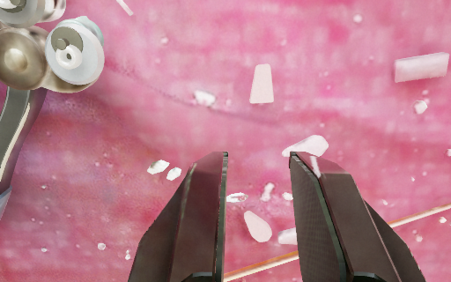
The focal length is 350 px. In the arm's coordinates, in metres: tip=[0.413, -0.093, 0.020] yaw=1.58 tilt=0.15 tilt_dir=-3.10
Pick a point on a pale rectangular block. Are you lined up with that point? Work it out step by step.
Pale rectangular block: pixel (410, 68)
Spot straight below the gripper: (254, 117)
Offset right in the image ≈ 0.057 m
Offset up in the image ≈ 0.024 m
Image right, in the arm's axes = (cos(yaw), sin(yaw)) = (cos(1.58), sin(1.58)) = (-0.009, 1.000)
Image up, in the arm's axes = (-sin(yaw), cos(yaw)) = (-1.000, -0.009)
Move = offset right × image right + offset up × image up = 0.057 × (-0.009, 1.000) + 0.024 × (-1.000, -0.009) = (-0.025, 0.057) m
New position = tip + move = (0.413, -0.093) + (-0.025, 0.057) = (0.388, -0.036) m
Distance to move = √((-0.025)² + 0.057²) = 0.062 m
Lined up (within 0.02 m)? 0.062 ≥ 0.02, so no
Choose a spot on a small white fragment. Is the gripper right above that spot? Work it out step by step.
Small white fragment: pixel (242, 196)
Spot straight below the gripper: (254, 117)
Offset right in the image ≈ -0.002 m
Offset up in the image ≈ -0.037 m
Image right, in the arm's axes = (cos(yaw), sin(yaw)) = (cos(1.58), sin(1.58)) = (-0.009, 1.000)
Image up, in the arm's axes = (-sin(yaw), cos(yaw)) = (-1.000, -0.009)
Move = offset right × image right + offset up × image up = -0.002 × (-0.009, 1.000) + (-0.037) × (-1.000, -0.009) = (0.037, -0.002) m
New position = tip + move = (0.413, -0.093) + (0.037, -0.002) = (0.450, -0.095) m
Distance to move = √(0.037² + (-0.002)²) = 0.037 m
Lined up (within 0.02 m)? 0.037 ≥ 0.02, so no
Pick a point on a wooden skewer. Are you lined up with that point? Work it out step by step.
Wooden skewer: pixel (260, 265)
Spot straight below the gripper: (254, 117)
Offset right in the image ≈ 0.008 m
Offset up in the image ≈ -0.075 m
Image right, in the arm's axes = (cos(yaw), sin(yaw)) = (cos(1.58), sin(1.58)) = (-0.009, 1.000)
Image up, in the arm's axes = (-sin(yaw), cos(yaw)) = (-1.000, -0.009)
Move = offset right × image right + offset up × image up = 0.008 × (-0.009, 1.000) + (-0.075) × (-1.000, -0.009) = (0.075, 0.009) m
New position = tip + move = (0.413, -0.093) + (0.075, 0.009) = (0.488, -0.084) m
Distance to move = √(0.075² + 0.009²) = 0.076 m
Lined up (within 0.02 m)? 0.076 ≥ 0.02, so no
